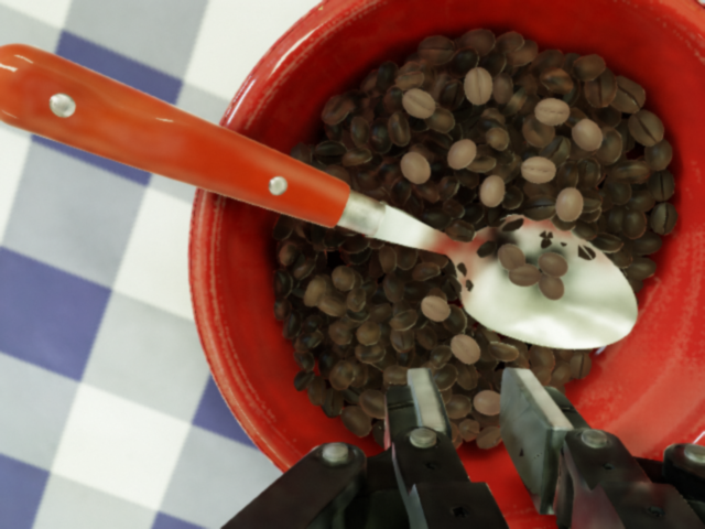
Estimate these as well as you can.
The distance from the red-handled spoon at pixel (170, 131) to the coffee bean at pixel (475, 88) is 3 inches.
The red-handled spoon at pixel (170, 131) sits 5 inches from the camera.
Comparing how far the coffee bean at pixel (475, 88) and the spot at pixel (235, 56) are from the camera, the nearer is the coffee bean at pixel (475, 88).
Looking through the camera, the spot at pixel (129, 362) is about 9 inches away.
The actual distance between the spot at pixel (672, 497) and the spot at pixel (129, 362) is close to 7 inches.
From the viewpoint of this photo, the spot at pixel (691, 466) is 4 inches away.
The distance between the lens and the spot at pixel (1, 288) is 9 inches.
